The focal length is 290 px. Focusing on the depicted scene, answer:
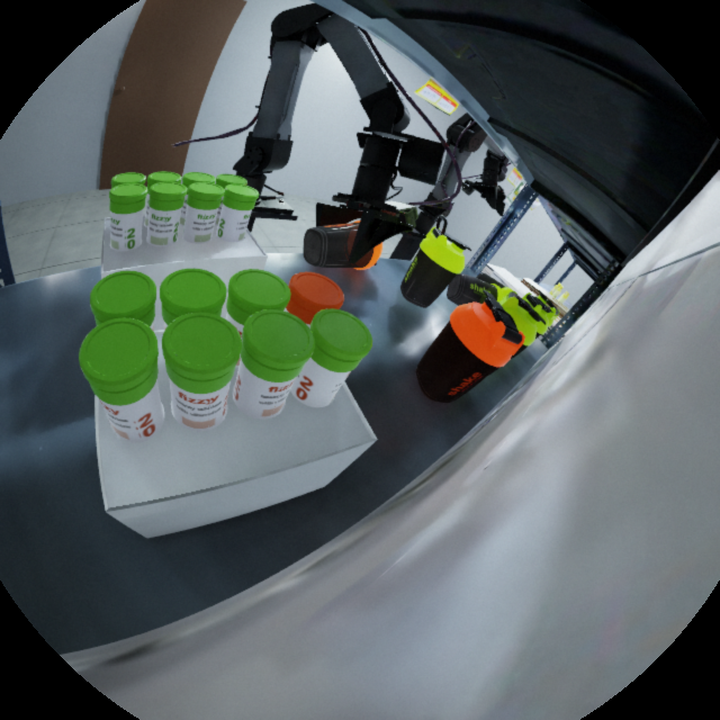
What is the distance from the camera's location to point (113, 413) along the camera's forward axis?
84 mm

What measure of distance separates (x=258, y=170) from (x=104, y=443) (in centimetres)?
50.2

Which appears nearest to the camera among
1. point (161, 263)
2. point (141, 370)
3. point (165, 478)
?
point (141, 370)

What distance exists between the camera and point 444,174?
746mm

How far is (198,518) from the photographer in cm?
13.5

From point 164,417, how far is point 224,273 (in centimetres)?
15.2

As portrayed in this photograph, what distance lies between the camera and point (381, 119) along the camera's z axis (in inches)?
12.66

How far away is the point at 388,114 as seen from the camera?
0.314 m

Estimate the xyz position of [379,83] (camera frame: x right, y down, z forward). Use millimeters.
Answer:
(29, -405, 289)

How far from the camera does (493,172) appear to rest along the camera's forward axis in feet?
2.614

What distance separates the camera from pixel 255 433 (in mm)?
136

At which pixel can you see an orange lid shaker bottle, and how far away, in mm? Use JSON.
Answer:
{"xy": [443, 384], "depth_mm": 327}

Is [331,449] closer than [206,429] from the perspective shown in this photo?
No

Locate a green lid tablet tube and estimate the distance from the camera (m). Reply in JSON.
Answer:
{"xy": [262, 359], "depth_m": 0.110}

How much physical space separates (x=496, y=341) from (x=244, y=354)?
0.243m

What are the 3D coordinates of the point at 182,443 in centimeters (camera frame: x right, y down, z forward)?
(-8.2, 3.9, 11.3)

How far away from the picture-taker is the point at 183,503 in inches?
4.06

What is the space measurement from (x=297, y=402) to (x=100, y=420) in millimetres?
108

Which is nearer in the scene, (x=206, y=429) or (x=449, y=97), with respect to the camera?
(x=206, y=429)
